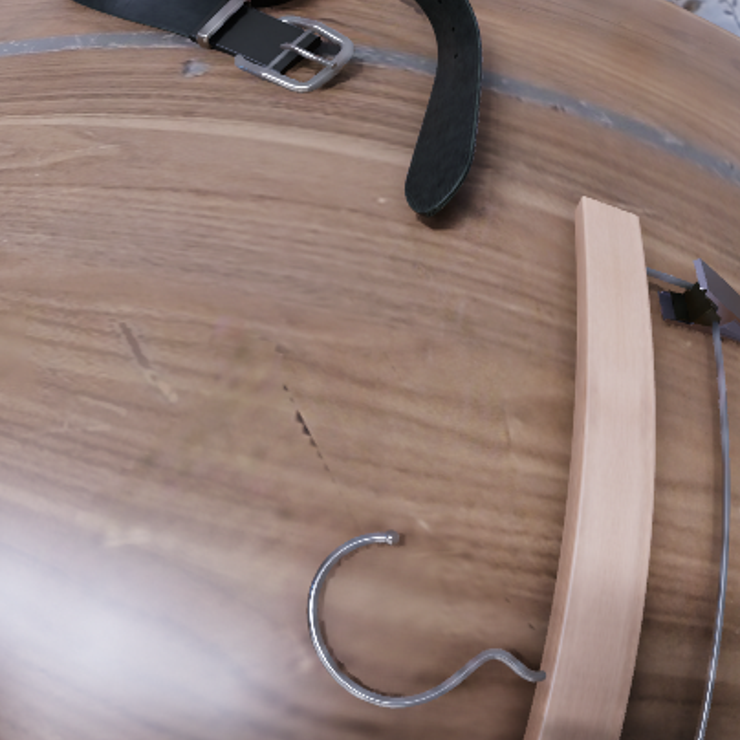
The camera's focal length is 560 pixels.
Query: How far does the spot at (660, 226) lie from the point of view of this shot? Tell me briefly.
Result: Maybe 0.23 m.
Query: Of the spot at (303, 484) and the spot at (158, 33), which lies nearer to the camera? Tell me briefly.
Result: The spot at (303, 484) is the nearer one.
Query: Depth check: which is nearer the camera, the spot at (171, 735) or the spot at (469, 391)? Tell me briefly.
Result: Looks like the spot at (171, 735).
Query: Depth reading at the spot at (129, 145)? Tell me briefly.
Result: 0.22 m from the camera.
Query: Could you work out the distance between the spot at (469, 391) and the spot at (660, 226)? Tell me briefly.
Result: Approximately 0.14 m.
